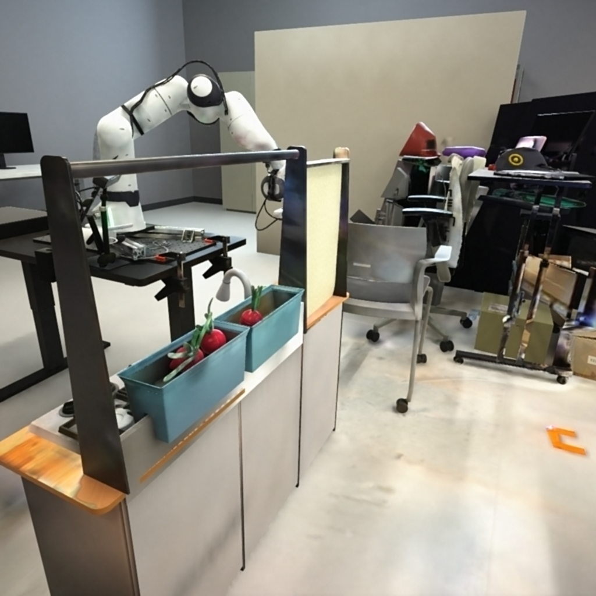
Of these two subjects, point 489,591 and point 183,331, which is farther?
point 183,331

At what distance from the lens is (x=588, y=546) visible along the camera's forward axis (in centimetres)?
130.2

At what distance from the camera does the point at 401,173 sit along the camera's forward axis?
10.174 feet

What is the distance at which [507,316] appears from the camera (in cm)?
212.8

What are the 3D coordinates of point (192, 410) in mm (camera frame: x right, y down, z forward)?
(-187, 200, 792)

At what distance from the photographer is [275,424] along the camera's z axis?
1228 millimetres

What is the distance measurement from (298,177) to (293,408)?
667mm

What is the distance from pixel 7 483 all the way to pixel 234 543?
0.87 m

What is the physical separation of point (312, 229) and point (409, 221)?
2143 mm

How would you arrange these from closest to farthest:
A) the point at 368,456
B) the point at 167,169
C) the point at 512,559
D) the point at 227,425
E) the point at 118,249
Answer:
1. the point at 167,169
2. the point at 227,425
3. the point at 512,559
4. the point at 118,249
5. the point at 368,456

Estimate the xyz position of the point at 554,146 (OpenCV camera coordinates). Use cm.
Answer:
(139.6, -82.1, 241.1)

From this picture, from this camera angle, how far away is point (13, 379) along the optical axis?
206.6cm

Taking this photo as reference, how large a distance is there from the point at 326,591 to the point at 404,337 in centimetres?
163.6

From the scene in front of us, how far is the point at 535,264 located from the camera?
234.6cm

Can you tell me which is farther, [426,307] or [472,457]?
[426,307]

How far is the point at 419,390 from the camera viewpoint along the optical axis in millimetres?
2069

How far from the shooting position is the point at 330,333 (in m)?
1.52
